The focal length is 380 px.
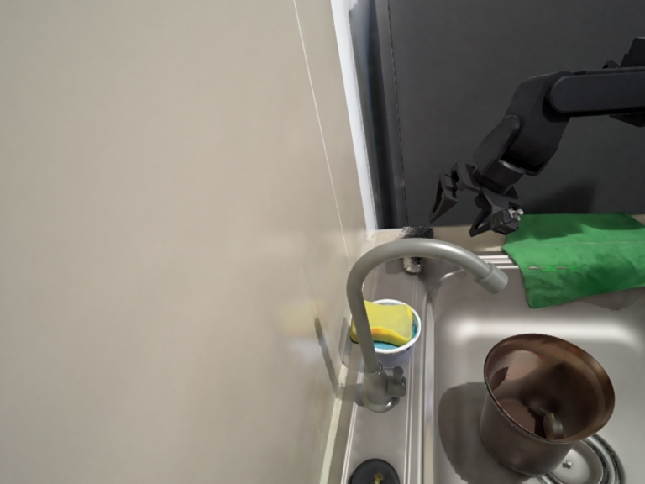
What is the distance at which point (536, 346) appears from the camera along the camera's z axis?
1.804ft

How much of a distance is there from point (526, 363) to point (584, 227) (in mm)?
340

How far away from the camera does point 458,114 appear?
2.633ft

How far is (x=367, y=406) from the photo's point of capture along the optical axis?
1.740 feet

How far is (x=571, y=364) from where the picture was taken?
52.8cm

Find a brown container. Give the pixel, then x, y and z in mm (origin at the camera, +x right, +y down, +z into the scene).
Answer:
(587, 405), at (350, 216, 506)

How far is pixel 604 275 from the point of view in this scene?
2.147ft

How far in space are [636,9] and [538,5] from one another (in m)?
0.154

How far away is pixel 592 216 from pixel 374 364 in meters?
0.586

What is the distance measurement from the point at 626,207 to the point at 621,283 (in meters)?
0.315

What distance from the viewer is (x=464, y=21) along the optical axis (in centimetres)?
69.8

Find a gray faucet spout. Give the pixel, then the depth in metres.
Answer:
[474, 265], 0.352 metres

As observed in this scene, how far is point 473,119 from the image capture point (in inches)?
31.62

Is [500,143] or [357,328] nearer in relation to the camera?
[357,328]

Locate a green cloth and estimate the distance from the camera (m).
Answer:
(535,244), 0.714 m

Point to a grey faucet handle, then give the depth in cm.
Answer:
(398, 390), 50.5 cm

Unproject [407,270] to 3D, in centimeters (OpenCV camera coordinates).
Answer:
(16.0, 5.4, 72.0)

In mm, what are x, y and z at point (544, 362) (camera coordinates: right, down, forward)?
(323, 175, 558)

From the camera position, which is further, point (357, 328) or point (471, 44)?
point (471, 44)

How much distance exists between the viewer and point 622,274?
2.097 feet

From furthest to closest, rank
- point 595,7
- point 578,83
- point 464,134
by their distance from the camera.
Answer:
point 464,134 → point 595,7 → point 578,83
